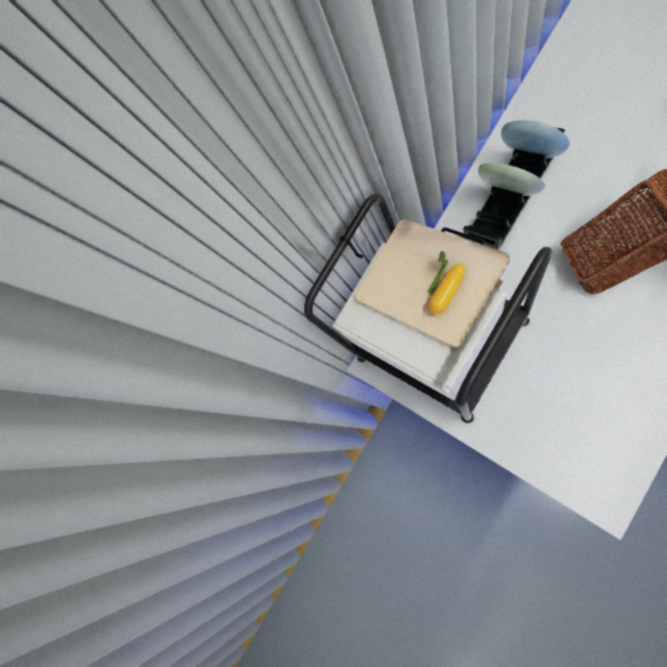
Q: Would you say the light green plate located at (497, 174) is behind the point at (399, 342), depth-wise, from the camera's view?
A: Yes.
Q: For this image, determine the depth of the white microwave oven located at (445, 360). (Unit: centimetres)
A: 75.5 cm.
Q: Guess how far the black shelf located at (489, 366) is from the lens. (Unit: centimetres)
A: 91.7 cm.
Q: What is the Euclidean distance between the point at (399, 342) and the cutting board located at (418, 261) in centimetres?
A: 19.6 cm.
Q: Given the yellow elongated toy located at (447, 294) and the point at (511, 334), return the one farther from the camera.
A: The point at (511, 334).
